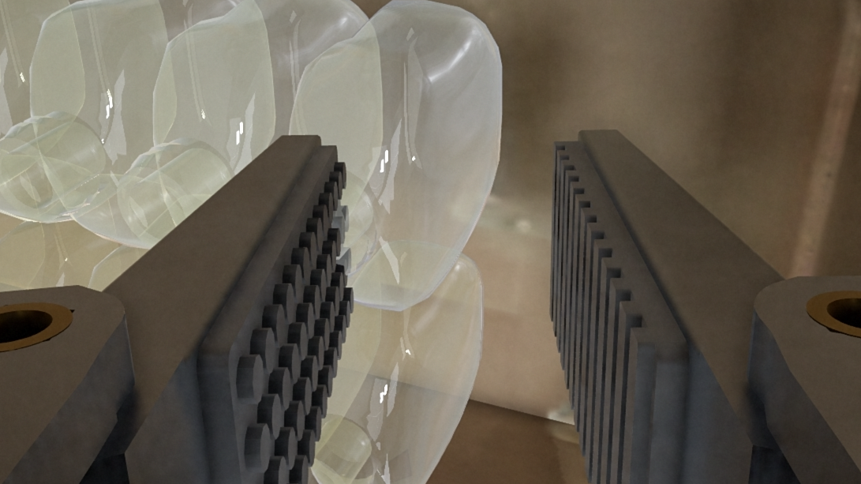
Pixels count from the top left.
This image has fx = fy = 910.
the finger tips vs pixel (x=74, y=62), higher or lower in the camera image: lower
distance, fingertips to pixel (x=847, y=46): 2.3 inches
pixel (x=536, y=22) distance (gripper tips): 1.6 inches
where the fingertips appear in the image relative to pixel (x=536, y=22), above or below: below
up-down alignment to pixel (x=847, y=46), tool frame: up: 0.8 inches
